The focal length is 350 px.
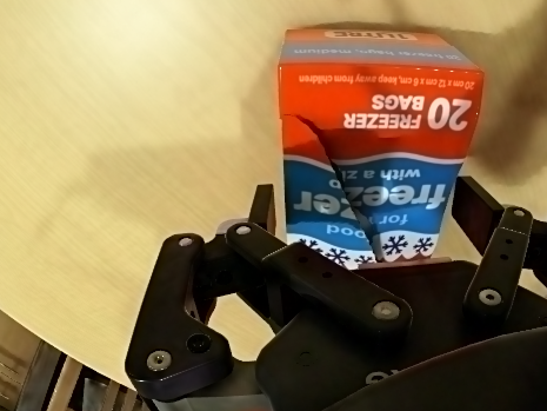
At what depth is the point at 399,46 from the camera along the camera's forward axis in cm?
12.5

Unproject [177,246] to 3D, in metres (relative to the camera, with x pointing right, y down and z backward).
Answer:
(-0.031, 0.013, -0.108)

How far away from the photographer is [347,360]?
6.9 centimetres

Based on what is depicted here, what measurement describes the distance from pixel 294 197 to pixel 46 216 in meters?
0.225

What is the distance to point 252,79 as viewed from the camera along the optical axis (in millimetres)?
171

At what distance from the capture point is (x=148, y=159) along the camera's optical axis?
0.208 metres

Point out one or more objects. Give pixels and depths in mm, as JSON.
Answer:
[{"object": "orange zip bag box", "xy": [374, 98], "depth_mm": 117}]

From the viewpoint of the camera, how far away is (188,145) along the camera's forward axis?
200 millimetres

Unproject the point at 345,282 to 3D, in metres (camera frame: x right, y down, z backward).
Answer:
(0.017, 0.018, -0.082)

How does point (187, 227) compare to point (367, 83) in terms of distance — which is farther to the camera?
point (187, 227)

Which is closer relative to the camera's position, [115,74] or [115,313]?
[115,74]

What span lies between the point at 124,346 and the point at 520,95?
0.471 meters

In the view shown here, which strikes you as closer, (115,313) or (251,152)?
(251,152)

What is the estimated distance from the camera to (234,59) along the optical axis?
165 mm

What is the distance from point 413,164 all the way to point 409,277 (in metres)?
0.059

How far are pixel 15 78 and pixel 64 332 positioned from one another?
0.355 metres

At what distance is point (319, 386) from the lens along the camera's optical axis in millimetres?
64

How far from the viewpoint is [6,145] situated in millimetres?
209
